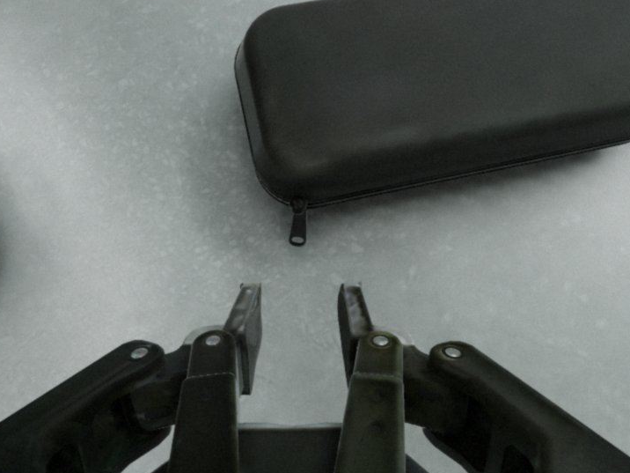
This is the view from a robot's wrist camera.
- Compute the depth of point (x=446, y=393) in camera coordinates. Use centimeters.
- 11.0 centimeters or so.
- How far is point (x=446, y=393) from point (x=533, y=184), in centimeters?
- The distance is about 19.4 centimeters.
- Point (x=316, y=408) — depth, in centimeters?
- Roughly 22.8 centimeters.
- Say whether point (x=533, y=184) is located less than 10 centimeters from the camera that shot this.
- no
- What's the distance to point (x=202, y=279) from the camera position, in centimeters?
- The camera is 23.9 centimeters from point (x=202, y=279).
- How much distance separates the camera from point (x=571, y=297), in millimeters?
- Its depth is about 248 millimeters.
